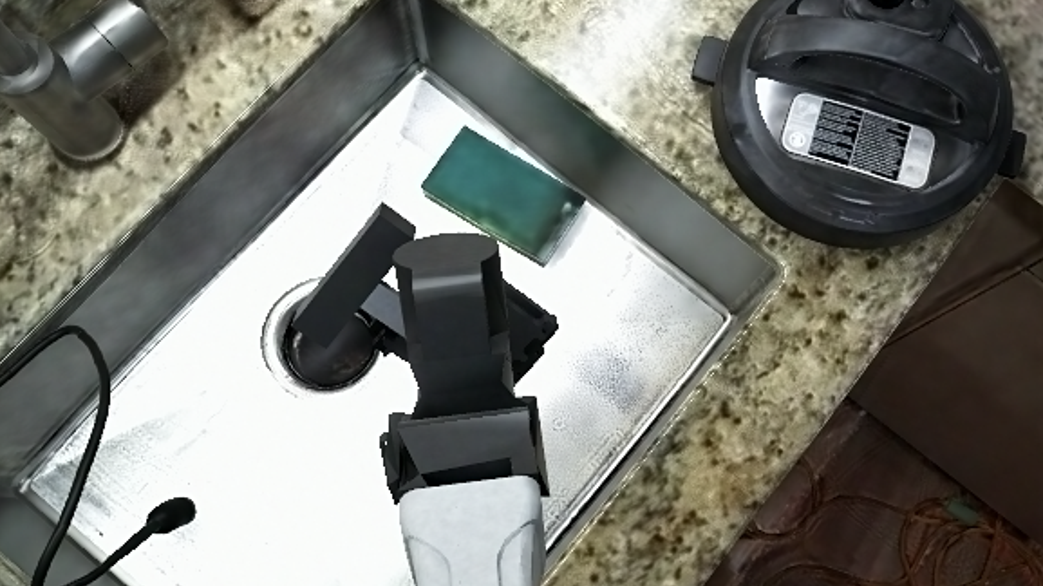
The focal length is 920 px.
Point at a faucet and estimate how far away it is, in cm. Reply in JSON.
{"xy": [73, 85], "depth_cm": 60.7}
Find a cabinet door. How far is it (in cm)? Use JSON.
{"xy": [957, 386], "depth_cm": 116.6}
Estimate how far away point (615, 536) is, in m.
0.645
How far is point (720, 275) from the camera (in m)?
0.800
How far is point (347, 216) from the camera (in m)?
0.840
